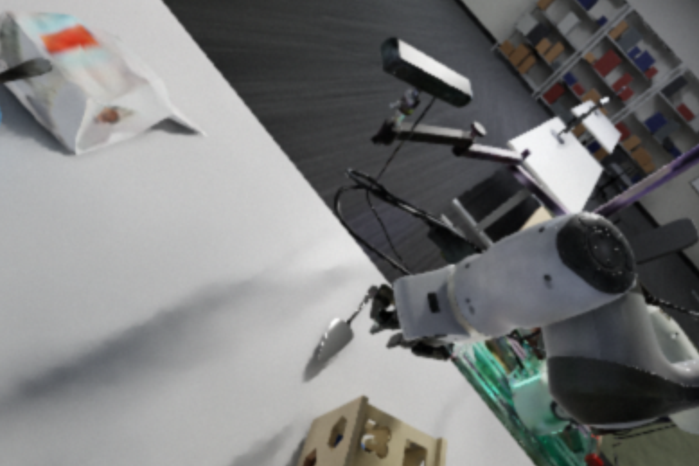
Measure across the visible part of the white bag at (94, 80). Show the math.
True span ≈ 17.8 cm
Opposite edges: (46, 129), (127, 48)
Span in the image = √((127 − 46)² + (129 − 48)²) = 115 px
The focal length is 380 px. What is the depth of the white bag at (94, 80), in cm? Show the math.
Depth = focal length × true span ÷ span in the image = 380 × 17.8 ÷ 115 = 58.8 cm
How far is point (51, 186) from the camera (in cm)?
52.4
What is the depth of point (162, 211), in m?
0.598
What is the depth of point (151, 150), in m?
0.644
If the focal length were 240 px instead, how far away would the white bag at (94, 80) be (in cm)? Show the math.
Depth = focal length × true span ÷ span in the image = 240 × 17.8 ÷ 115 = 37.1 cm
